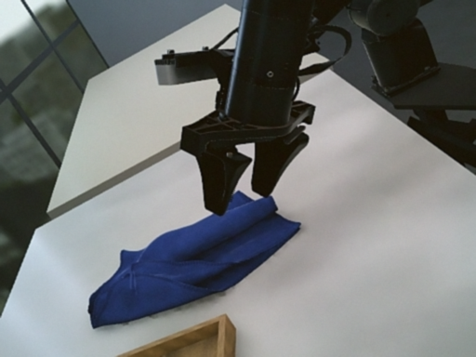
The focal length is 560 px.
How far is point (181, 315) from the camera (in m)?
0.710
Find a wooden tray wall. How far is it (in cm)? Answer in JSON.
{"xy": [196, 331], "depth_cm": 63.0}
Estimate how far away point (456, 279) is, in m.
0.542
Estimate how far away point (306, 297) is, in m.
0.625
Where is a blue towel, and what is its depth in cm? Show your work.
Location: (231, 240)
Opposite edges: (89, 313), (280, 215)
Span in the image = √((280 - 89)² + (313 - 215)²) = 215 px
Real span ≈ 29.6 cm
Distance = focal length × real span / span in the image = 560 × 29.6 / 215 = 77.1 cm
